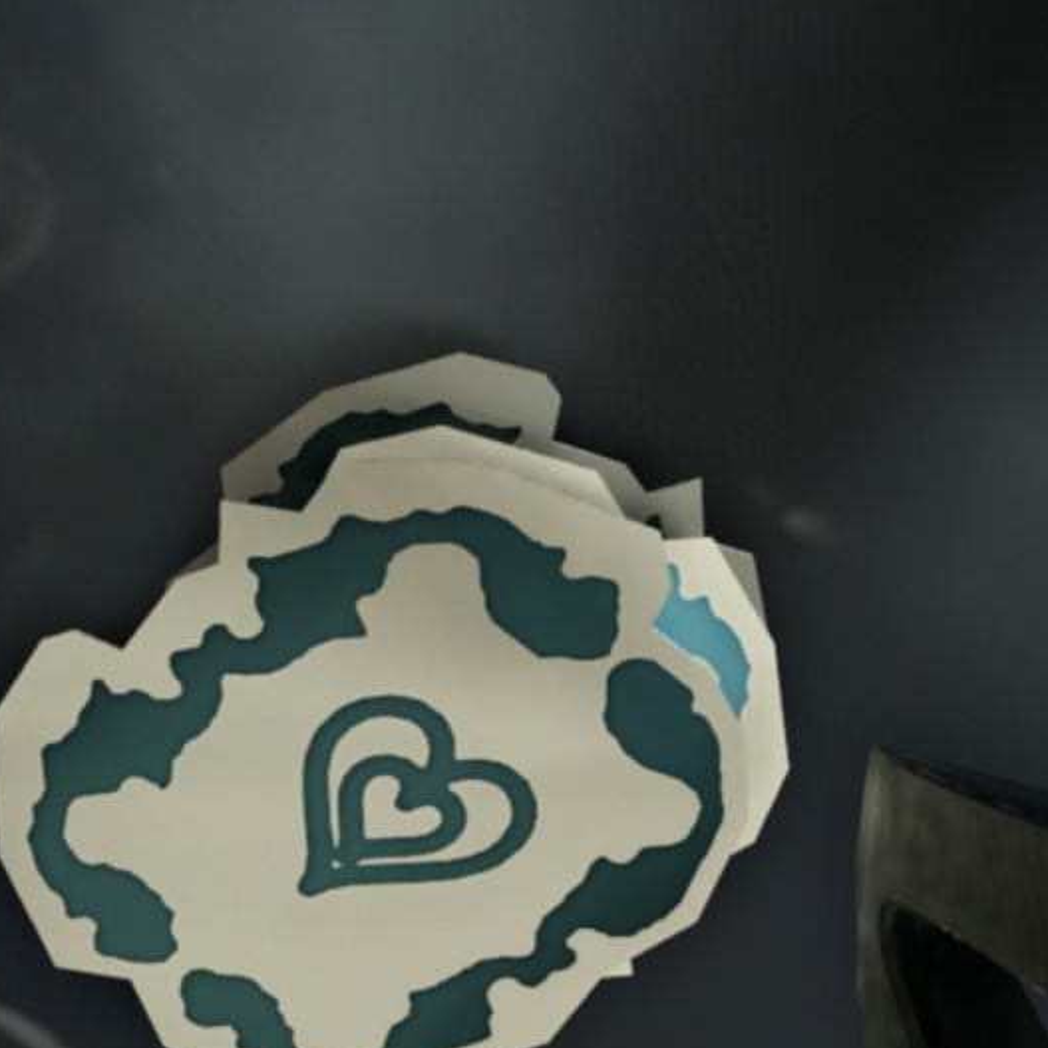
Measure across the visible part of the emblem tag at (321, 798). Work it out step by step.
Real span: about 6.3 cm
Endpoints: (32, 921), (680, 646)
Span in pixels = sqrt((680 - 32)^2 + (921 - 646)^2) = 704 px
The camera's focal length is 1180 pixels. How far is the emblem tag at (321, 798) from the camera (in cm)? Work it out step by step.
Distance = focal length * real span / span in pixels = 1180 * 6.3 / 704 = 10.6 cm
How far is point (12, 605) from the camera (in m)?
0.105
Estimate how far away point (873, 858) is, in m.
0.086
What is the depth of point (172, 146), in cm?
9.4
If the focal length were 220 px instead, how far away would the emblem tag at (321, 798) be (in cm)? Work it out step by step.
Distance = focal length * real span / span in pixels = 220 * 6.3 / 704 = 2.0 cm
